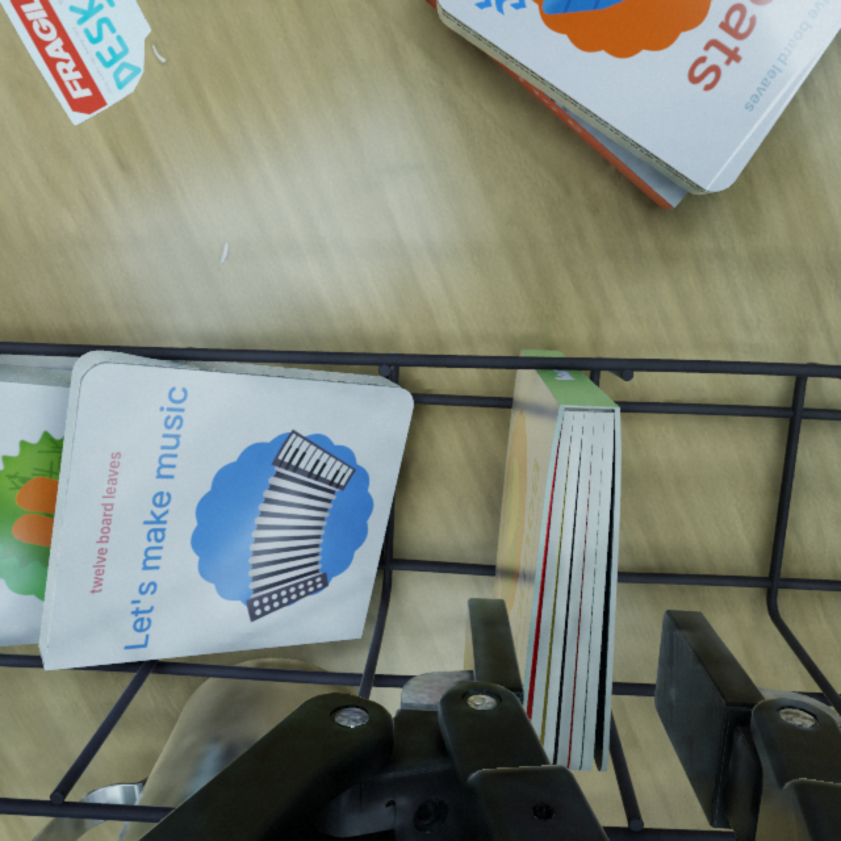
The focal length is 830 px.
* **finger alignment to the book @ x=668, y=197:** right by 40 mm; up by 94 mm
* **forward gripper travel left to the white book @ x=234, y=526:** 78 mm
* **distance from camera to the black wire rack @ x=796, y=369:** 221 mm
